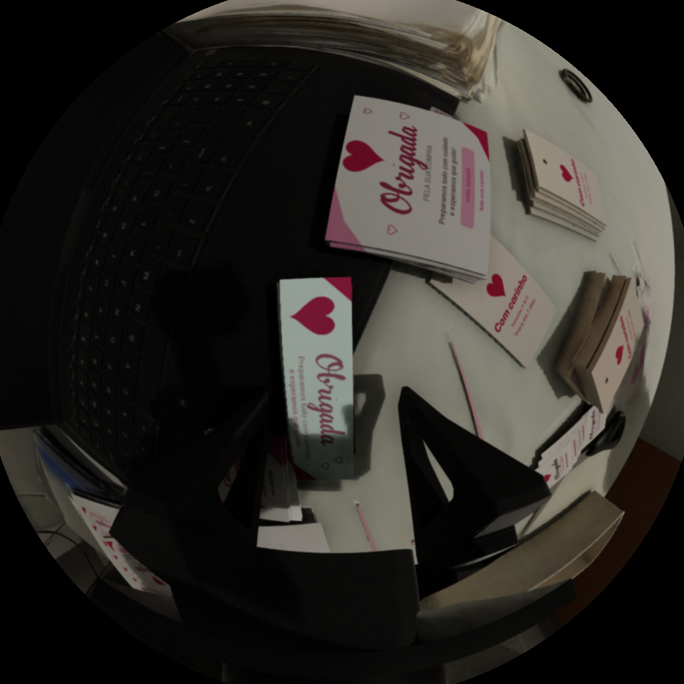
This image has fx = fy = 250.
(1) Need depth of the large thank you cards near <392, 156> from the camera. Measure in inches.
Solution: Somewhere near 3.3in.
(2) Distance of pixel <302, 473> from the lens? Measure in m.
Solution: It's 0.099m away.
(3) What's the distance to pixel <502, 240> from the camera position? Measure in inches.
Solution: The camera is 4.7in from pixel <502, 240>.
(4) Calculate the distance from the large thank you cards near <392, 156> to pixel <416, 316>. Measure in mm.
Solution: Estimated: 80mm.
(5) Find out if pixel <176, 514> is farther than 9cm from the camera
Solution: No.
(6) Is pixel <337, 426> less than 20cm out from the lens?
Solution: Yes.
